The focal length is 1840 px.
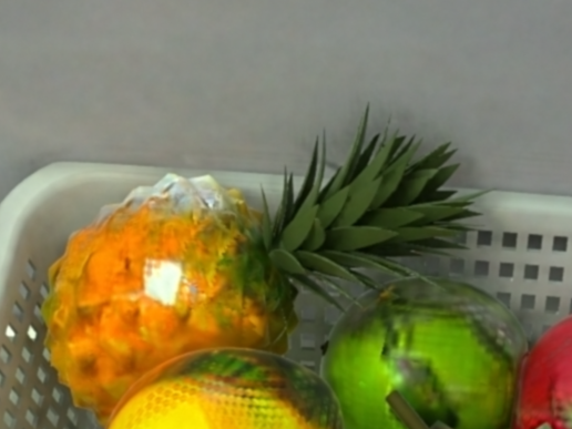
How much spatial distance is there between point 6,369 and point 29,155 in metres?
0.098

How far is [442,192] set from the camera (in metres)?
0.741

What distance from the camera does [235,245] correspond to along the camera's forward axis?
0.719 meters

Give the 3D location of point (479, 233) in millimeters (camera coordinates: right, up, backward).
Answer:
(83, -8, -790)

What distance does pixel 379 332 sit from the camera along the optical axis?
2.475 feet

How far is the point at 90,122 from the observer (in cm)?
76.4

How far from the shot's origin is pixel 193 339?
0.710 metres

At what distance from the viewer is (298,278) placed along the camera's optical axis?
0.741 meters

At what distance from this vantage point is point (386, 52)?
2.335ft

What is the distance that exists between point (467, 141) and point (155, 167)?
133 mm

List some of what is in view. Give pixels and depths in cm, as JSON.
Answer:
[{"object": "orange pineapple", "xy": [120, 289], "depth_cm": 71.4}, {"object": "large yellow fruit", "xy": [246, 422], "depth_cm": 65.6}]

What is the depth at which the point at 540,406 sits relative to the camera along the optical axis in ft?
2.403

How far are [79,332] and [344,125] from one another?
0.443 feet

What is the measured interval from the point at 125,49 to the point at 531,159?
6.65 inches

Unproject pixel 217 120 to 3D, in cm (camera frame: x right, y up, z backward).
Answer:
(-2.8, 3.8, -75.4)
